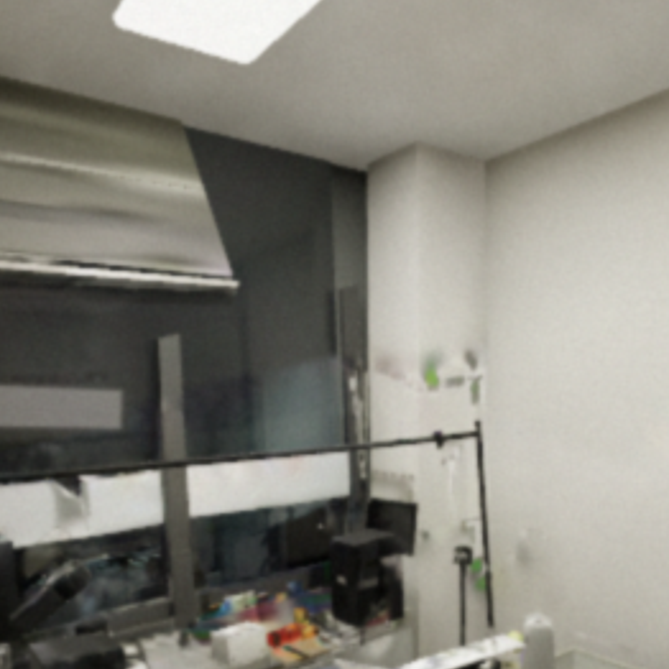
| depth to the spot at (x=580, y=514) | 254 centimetres |
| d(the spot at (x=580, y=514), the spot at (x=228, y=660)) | 155 centimetres |
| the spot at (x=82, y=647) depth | 173 centimetres |
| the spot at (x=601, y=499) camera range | 246 centimetres |
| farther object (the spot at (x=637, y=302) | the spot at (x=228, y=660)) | the spot at (x=637, y=302) |
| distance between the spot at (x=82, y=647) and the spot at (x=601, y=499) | 198 centimetres |
